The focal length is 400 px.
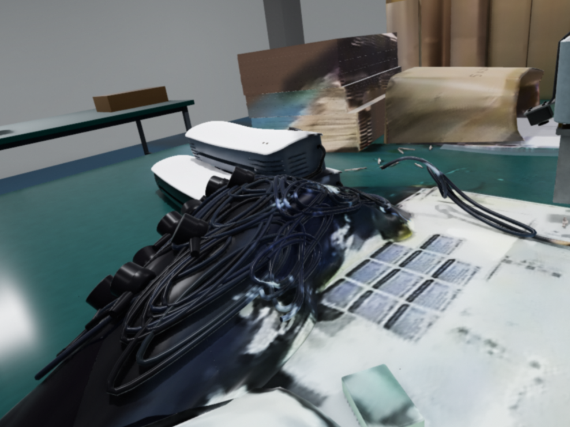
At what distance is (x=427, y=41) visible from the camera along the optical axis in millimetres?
1585

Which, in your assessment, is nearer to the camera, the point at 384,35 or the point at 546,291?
the point at 546,291

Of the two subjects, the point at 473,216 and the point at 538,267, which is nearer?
the point at 538,267

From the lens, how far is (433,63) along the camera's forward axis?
1.597 metres

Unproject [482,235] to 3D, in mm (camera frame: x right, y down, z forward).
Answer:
(263, 30, 527)

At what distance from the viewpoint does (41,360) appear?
0.412 meters

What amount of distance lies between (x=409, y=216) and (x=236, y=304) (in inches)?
13.58

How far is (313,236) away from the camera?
0.486 m

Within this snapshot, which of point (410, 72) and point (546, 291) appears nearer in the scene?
point (546, 291)

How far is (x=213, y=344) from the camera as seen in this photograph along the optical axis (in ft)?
1.141

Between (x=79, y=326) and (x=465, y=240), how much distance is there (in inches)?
19.30

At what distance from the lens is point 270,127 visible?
1.129 m

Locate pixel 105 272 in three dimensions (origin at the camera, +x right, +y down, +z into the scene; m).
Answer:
(-0.263, 0.087, 0.580)

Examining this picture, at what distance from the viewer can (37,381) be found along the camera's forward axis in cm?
38.3

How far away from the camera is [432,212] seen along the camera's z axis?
24.35 inches

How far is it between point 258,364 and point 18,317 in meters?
0.344

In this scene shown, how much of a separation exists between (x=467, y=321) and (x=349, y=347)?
0.116 metres
